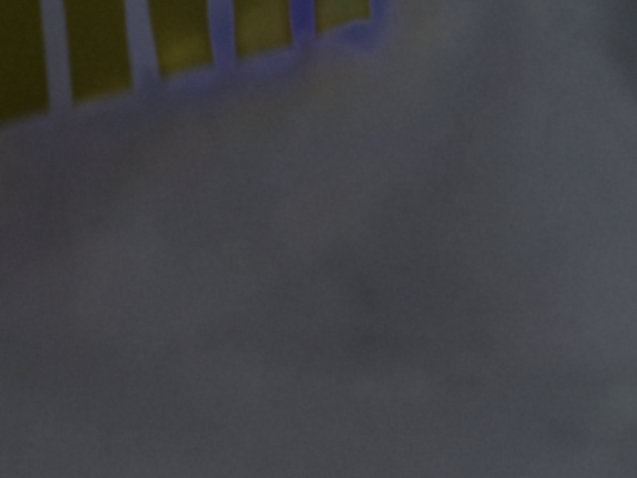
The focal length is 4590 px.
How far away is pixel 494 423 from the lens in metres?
0.533

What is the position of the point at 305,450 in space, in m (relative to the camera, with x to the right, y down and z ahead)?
(-0.001, 0.025, 0.533)

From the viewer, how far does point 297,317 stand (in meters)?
0.541

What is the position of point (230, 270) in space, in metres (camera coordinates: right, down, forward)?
(-0.010, 0.004, 0.543)

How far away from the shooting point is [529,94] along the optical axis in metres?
0.553

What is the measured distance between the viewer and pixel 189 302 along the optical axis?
0.541m

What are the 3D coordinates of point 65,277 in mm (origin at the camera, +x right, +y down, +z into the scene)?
(-30, 5, 541)

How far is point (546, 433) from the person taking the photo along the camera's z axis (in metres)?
0.533

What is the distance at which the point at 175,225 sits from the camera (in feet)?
1.784

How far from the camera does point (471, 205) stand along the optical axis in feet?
1.796

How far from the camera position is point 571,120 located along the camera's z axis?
55.2 centimetres

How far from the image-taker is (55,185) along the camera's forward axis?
1.782ft
